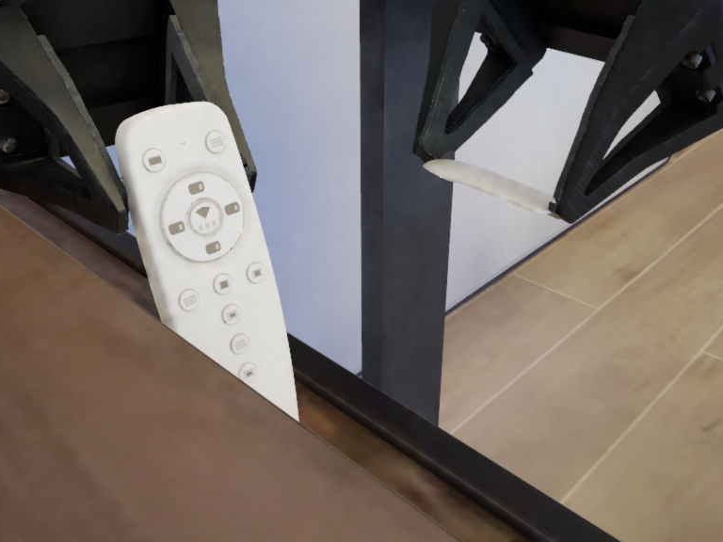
Prompt: Work out how much farther the spot at pixel (513, 149) lies from the camera than the spot at pixel (709, 100) does.
Response: 1.20 meters.

Prompt: Tell me if the spot at pixel (703, 223) is farther away than the white rounded battery cover located at (477, 177). Answer yes or no.
Response: Yes.

Prompt: Tell me by how much the spot at pixel (470, 277) is farther from the camera than the spot at pixel (53, 76).
Response: 1.24 meters.

Prompt: Can you measure the spot at pixel (53, 76) to the white rounded battery cover located at (477, 177)?
Response: 0.15 meters.

Prompt: dist the spot at pixel (709, 100) to the spot at pixel (572, 409)?
Response: 1.06 meters.

Prompt: Give me the range from the camera to the spot at pixel (568, 253).
Response: 1.69 meters.

Prompt: Tell me the distance from the camera to the spot at pixel (572, 409).
Response: 1.25 meters.

Prompt: If I drew a straight line from the spot at pixel (470, 277) to the spot at pixel (513, 149), how long would it be?
Response: 0.26 meters.

